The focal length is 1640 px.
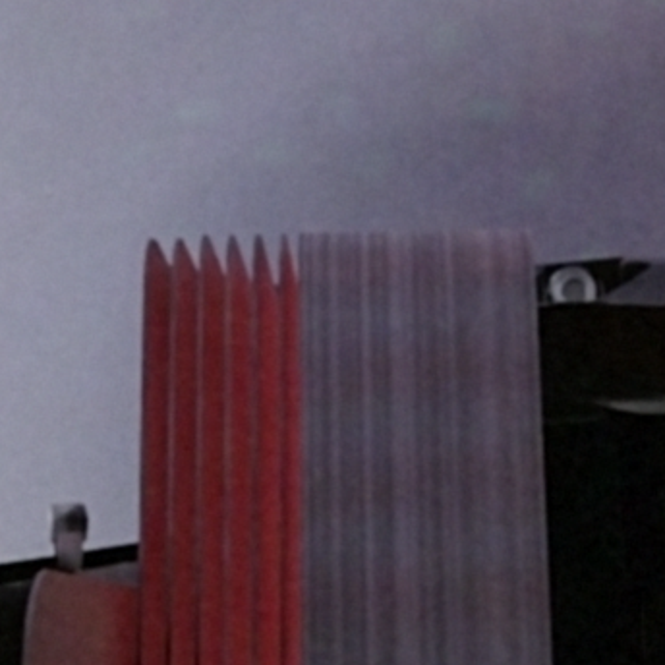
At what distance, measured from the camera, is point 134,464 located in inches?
26.16

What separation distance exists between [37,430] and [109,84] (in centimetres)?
14.3

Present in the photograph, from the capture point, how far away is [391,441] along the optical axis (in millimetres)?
88

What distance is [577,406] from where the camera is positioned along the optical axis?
0.658ft

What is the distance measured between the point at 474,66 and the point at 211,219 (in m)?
0.12

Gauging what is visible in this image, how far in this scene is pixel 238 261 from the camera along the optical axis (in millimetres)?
96

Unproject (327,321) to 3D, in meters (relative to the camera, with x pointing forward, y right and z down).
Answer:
(0.089, 0.000, -0.001)

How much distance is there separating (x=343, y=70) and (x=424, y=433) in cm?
52.9

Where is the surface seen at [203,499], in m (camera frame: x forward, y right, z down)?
(0.089, -0.007, 0.009)

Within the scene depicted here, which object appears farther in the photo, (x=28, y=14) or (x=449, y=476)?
(x=28, y=14)

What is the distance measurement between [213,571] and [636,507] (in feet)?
0.49

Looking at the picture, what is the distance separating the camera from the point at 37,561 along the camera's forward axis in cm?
24.7

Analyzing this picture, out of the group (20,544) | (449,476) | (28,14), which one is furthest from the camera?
(20,544)

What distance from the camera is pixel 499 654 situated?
0.09 m

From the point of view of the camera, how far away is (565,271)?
0.20 m

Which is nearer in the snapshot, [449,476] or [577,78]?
[449,476]

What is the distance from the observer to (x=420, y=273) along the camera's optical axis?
0.09 metres
